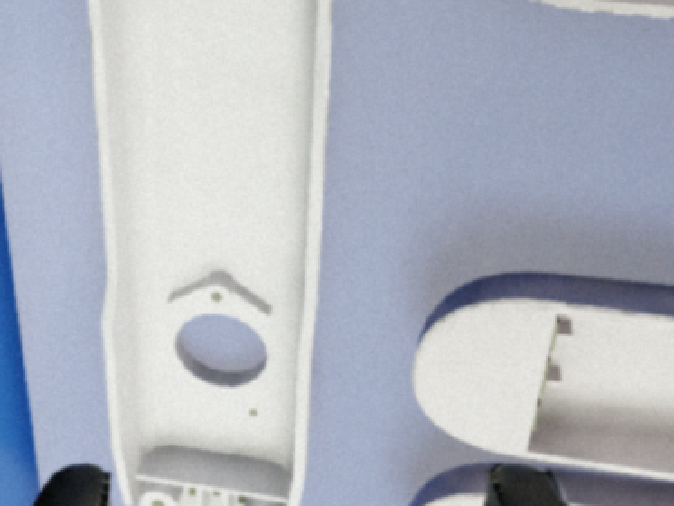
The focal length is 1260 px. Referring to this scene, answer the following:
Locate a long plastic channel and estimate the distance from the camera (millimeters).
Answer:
(219, 487), 188 millimeters

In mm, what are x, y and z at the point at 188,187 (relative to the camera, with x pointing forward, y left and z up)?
(165, 19, 9)

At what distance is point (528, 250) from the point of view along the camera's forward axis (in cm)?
16.8

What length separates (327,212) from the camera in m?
0.17

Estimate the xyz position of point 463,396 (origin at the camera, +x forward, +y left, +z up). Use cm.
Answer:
(16.9, -1.6, -1.9)

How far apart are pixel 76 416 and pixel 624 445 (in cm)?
8.4

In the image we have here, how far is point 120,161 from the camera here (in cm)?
15.9

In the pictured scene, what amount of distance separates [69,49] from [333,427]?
0.07m

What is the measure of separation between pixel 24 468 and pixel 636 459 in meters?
0.09

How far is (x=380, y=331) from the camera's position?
181 millimetres

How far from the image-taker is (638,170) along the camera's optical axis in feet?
0.52

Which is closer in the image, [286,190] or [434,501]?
[286,190]

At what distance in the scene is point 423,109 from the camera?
0.512 ft

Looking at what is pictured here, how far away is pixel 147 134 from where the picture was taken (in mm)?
160

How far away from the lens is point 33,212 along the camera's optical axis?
0.17 m

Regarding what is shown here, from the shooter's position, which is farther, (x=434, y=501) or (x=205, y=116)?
(x=434, y=501)

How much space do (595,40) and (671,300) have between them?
0.03m
